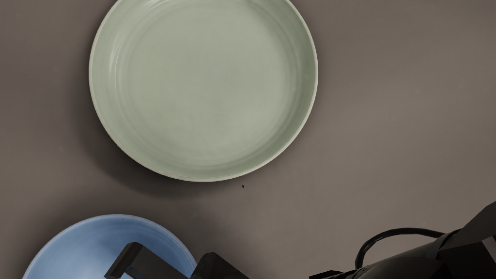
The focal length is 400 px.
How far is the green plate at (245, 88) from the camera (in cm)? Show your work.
Physical span ~ 19.7 cm
Edge pixels: (90, 91), (316, 91)
Apparent span = 316 - 90 = 226 px
Distance from the camera = focal length * physical span / apparent span = 400 * 19.7 / 226 = 34.9 cm
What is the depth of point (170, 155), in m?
0.351
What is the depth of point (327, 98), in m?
0.375
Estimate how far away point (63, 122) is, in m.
0.359
